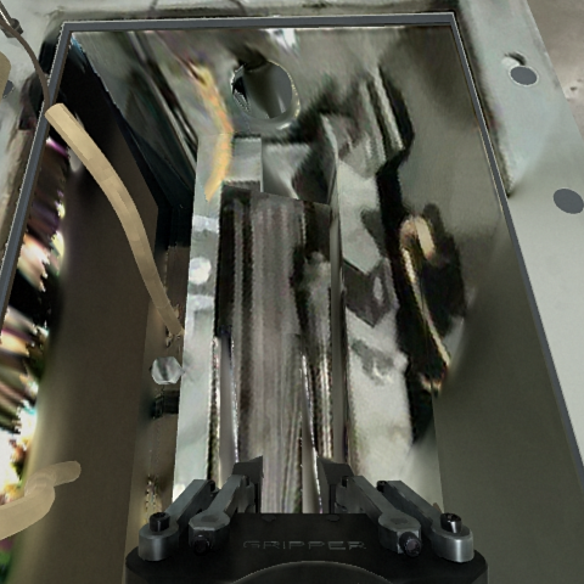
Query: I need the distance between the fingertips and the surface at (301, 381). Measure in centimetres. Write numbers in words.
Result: four centimetres
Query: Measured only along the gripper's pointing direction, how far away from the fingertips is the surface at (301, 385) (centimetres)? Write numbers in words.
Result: one centimetre
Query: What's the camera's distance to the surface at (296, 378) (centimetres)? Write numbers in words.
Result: twenty-three centimetres
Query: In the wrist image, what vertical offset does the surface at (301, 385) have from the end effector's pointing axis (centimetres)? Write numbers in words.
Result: up four centimetres
